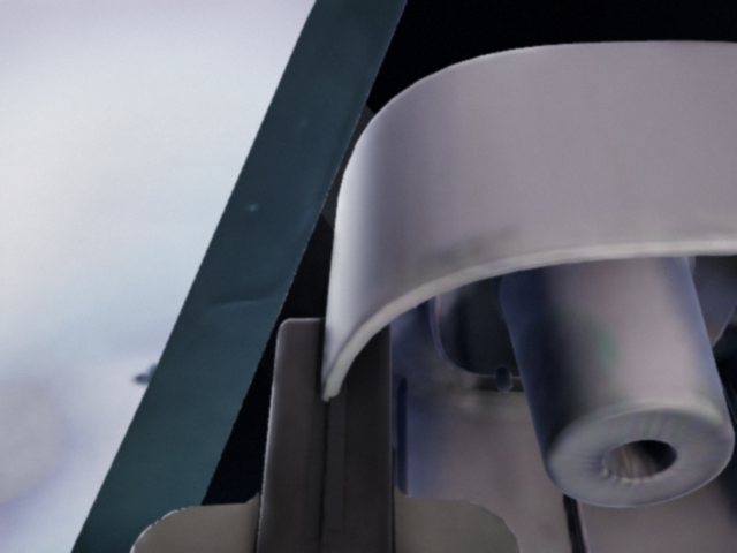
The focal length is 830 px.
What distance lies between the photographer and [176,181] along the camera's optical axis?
299mm

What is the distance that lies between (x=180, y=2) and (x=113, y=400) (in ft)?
0.576

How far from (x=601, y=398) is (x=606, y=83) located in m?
0.037

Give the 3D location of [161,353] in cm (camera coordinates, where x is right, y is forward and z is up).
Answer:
(-8.7, 35.0, -3.2)

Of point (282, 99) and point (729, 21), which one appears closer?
point (282, 99)

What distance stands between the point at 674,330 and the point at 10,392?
0.288 metres

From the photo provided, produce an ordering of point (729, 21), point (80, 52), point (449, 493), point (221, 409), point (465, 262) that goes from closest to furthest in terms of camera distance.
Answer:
1. point (465, 262)
2. point (449, 493)
3. point (80, 52)
4. point (221, 409)
5. point (729, 21)

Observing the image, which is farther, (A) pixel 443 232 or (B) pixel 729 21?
(B) pixel 729 21

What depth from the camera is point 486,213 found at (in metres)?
0.083

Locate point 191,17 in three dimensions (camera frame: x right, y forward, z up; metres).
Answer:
(-0.056, 0.263, 0.082)

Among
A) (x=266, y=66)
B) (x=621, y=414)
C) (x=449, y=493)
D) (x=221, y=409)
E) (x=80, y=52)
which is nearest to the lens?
(x=621, y=414)

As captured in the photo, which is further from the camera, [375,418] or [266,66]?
[266,66]

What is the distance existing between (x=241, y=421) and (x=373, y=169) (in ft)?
5.125

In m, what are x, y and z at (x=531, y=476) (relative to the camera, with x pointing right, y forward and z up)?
(0.029, 0.149, -0.036)

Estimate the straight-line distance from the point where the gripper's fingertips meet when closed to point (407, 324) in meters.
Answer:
0.035

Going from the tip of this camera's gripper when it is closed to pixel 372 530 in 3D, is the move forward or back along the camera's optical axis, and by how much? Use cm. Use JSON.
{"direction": "back", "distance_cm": 3.4}

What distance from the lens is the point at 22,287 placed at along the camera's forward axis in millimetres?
299

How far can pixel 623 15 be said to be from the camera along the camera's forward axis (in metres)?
1.380

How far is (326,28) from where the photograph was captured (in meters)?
0.287

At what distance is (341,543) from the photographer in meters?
0.077

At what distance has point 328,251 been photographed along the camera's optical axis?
52.6 cm

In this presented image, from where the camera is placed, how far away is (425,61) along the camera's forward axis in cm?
126.3

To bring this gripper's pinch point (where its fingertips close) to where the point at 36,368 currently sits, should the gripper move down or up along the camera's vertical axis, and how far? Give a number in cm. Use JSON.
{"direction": "down", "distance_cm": 2.3}

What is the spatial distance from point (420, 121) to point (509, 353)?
0.056 m

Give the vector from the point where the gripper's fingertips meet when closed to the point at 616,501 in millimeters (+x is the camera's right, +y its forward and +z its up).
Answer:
(38, 1, -18)

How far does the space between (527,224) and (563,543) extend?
80 mm

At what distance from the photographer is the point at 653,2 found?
1.392m
